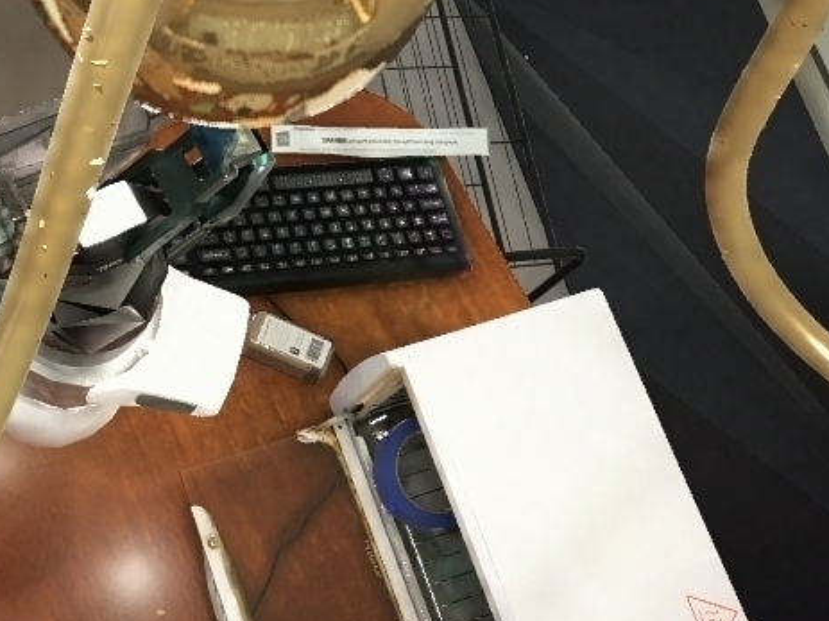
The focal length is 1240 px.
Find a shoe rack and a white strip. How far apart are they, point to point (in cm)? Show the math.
Shoe rack: at (548, 255), depth ≈ 178.4 cm
White strip: at (337, 138), depth ≈ 134.3 cm
Difference in the image plane ≈ 33.9 cm
Depth difference = 178.4 - 134.3 = 44.1 cm
Straight-line distance = √(difference in the image plane² + depth difference²) = √(33.9² + 44.1²) = 55.6 cm
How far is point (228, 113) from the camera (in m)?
0.313
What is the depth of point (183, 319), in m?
0.631
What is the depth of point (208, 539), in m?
1.129
